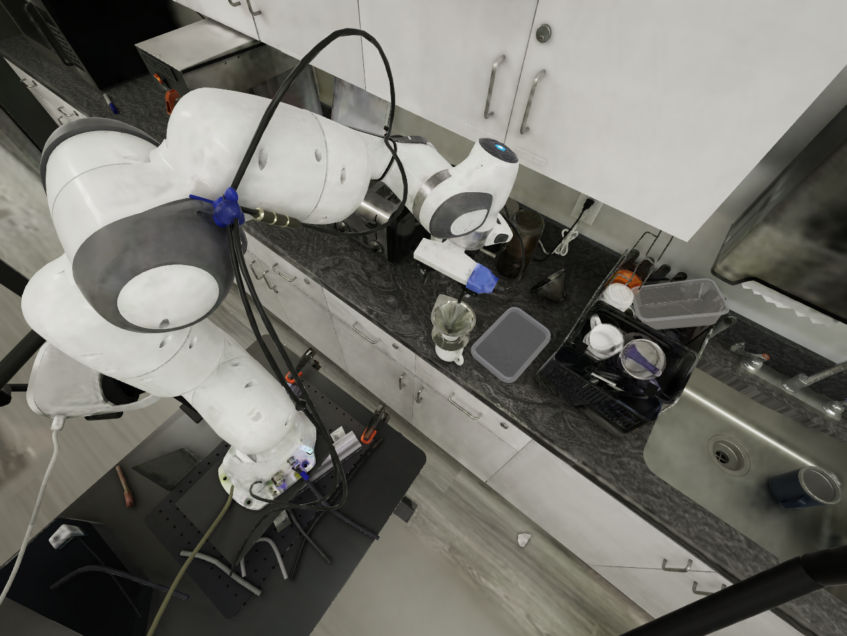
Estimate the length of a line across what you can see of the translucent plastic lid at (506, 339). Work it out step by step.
Real size ~ 15.1 cm
Edge pixels: (491, 326), (532, 361)
Size in pixels = sqrt((532 - 491)**2 + (361 - 326)**2) = 54 px
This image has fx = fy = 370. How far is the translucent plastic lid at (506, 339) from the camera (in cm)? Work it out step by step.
Distance = focal length * real size / size in pixels = 370 * 15.1 / 54 = 103.5 cm
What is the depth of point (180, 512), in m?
0.834
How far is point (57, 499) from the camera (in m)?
1.574
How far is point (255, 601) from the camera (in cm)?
76.2
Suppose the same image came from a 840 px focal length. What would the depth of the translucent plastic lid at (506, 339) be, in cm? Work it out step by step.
Distance = focal length * real size / size in pixels = 840 * 15.1 / 54 = 234.9 cm
